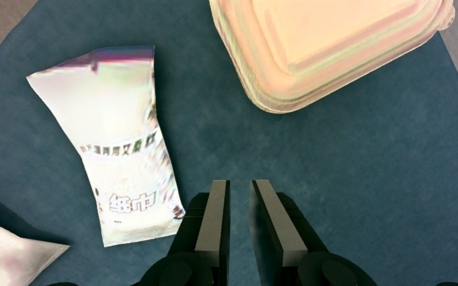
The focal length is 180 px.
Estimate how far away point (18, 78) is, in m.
0.187
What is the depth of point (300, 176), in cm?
24.6
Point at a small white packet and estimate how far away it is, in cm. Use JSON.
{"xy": [121, 124], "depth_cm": 17.6}
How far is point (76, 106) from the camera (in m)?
0.172
